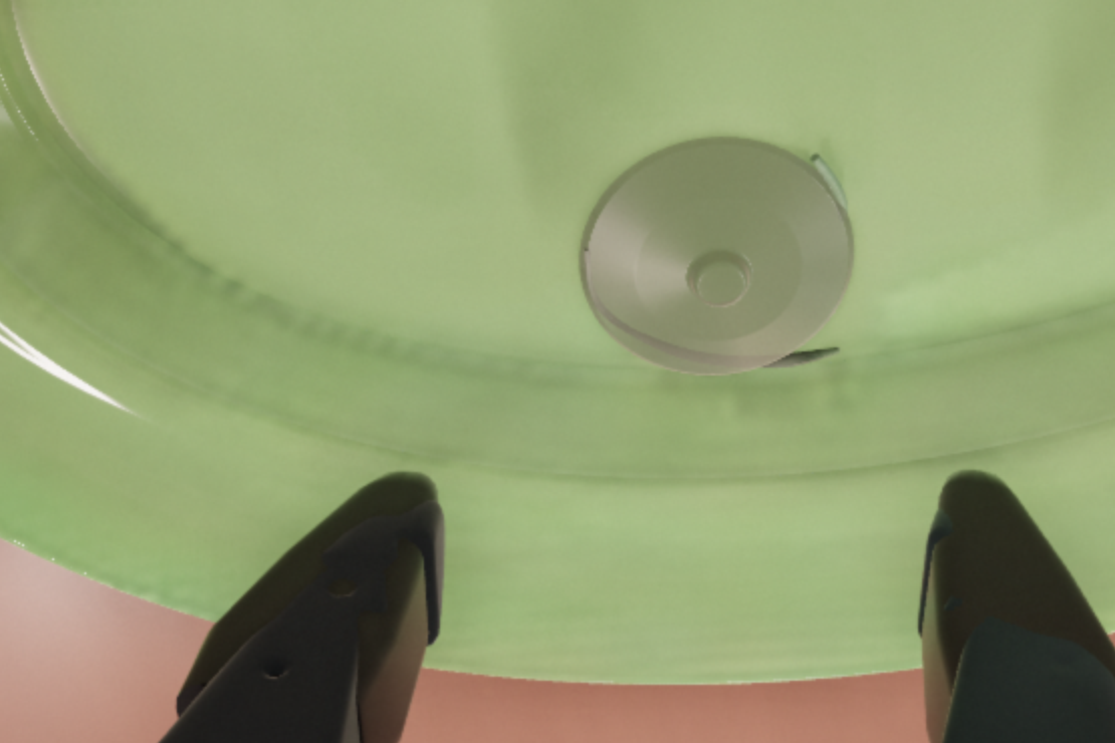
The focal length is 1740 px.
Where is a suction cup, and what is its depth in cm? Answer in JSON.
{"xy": [688, 221], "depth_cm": 17.0}
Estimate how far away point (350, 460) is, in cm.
17.6
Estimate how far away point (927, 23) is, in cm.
16.4
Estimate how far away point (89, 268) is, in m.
0.17
